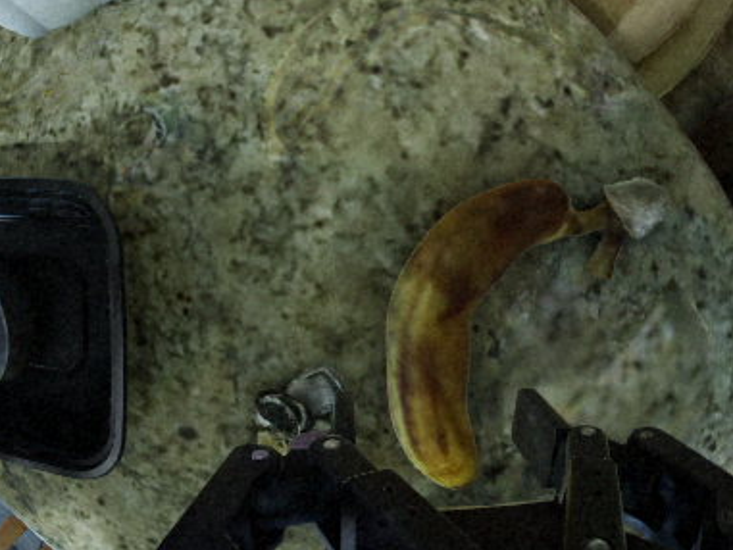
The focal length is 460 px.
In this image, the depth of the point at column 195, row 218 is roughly 22.0 centimetres.
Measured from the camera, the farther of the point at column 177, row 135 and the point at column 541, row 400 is the point at column 177, row 135.
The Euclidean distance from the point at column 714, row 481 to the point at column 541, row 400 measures 6.9 centimetres.
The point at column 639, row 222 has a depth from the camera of 20.6 centimetres.
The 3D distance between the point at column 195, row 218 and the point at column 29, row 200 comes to 8.6 centimetres.
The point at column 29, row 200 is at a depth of 18.1 centimetres.
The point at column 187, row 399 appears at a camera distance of 22.9 centimetres.
